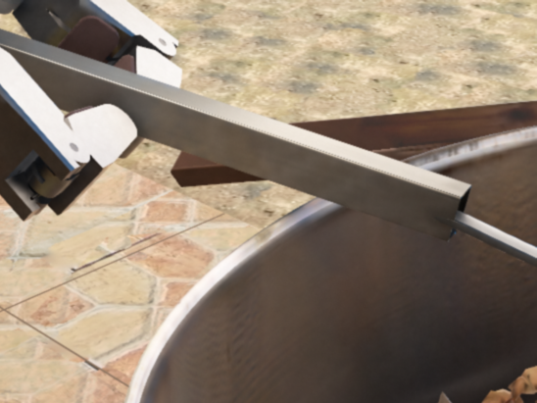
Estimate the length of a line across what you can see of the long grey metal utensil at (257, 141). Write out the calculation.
Real size ≈ 2.8 cm
Opposite edges: (248, 173), (266, 116)
Size in pixels = √((266 − 248)² + (173 − 116)²) = 60 px
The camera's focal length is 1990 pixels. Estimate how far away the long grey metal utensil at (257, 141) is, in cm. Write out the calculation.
Distance from the camera = focal length × real size / size in pixels = 1990 × 2.8 / 60 = 92.9 cm
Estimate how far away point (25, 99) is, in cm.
85.5
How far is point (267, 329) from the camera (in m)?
0.886
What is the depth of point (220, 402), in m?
0.849
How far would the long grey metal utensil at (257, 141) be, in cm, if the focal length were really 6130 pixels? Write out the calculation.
Distance from the camera = focal length × real size / size in pixels = 6130 × 2.8 / 60 = 286.1 cm
